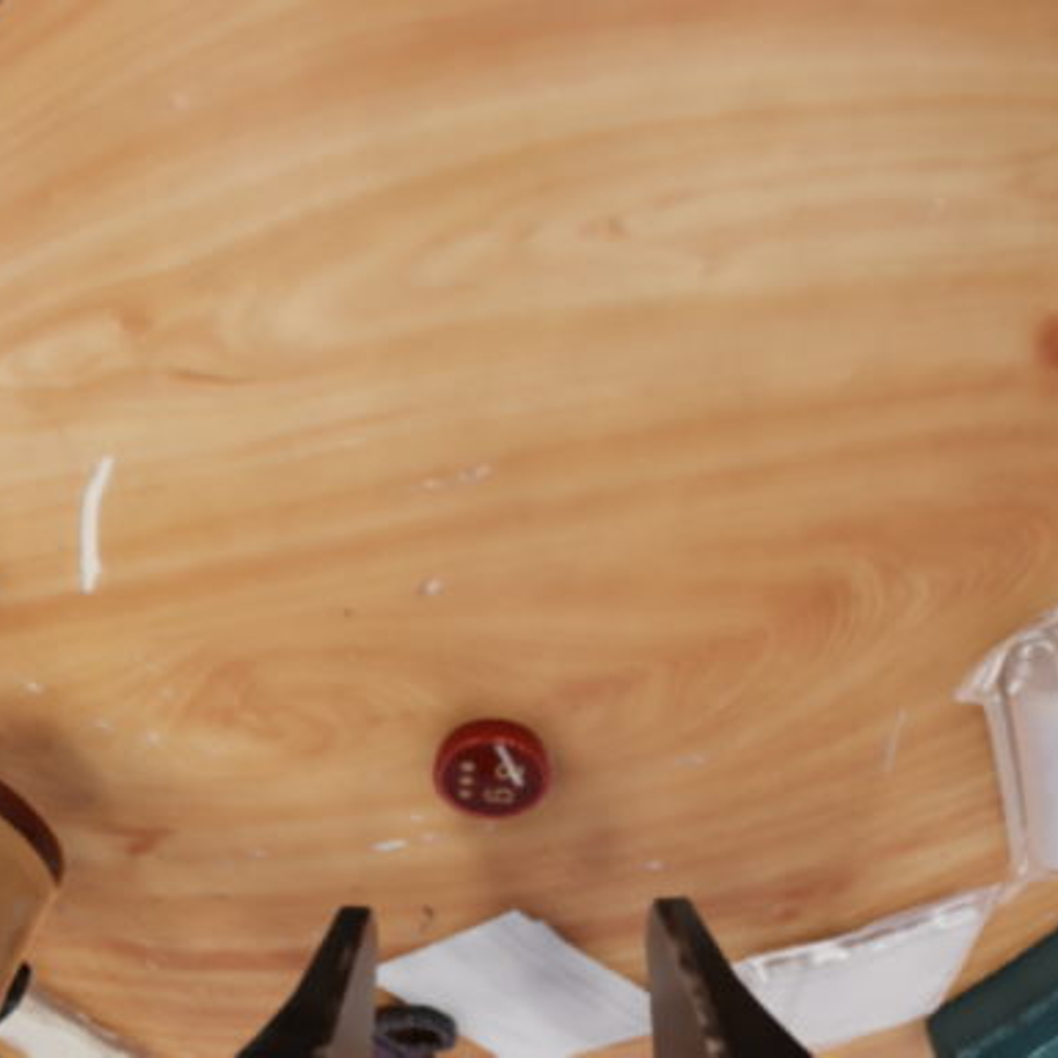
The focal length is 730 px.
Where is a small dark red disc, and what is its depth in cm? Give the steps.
Location: (489, 767)
Endpoints: (432, 768), (551, 768)
Size in the image = 551 - 432 = 119 px
Actual size: about 2.6 cm
Distance from the camera = focal length * actual size / size in the image = 730 * 2.6 / 119 = 15.9 cm
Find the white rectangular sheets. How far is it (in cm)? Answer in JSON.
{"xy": [508, 984], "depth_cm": 19.9}
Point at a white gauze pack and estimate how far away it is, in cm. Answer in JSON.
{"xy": [921, 962], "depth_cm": 19.3}
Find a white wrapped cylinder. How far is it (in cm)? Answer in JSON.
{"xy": [1031, 728], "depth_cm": 13.4}
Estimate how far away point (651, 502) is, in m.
0.135
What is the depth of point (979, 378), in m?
0.123
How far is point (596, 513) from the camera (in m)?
0.135
